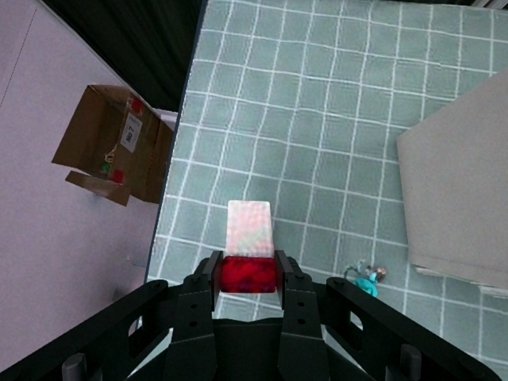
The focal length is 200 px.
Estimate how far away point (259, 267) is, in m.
0.140
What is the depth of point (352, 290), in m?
0.092
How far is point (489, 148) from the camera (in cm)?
14.4
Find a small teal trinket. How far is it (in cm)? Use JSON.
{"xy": [364, 282], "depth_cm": 20.3}
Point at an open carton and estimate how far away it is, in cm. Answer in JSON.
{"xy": [139, 158], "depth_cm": 74.2}
